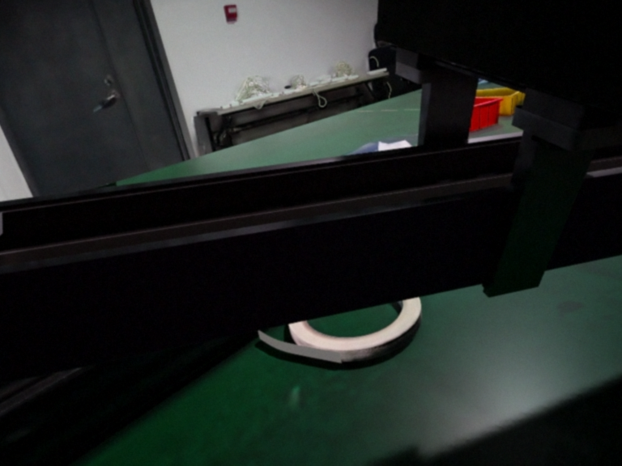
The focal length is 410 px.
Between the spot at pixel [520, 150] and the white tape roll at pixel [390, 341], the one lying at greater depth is the white tape roll at pixel [390, 341].
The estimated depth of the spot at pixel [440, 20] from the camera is 6.3 inches.
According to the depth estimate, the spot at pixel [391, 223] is 5.9 inches from the camera.
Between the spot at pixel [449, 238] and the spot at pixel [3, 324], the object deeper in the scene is the spot at pixel [449, 238].
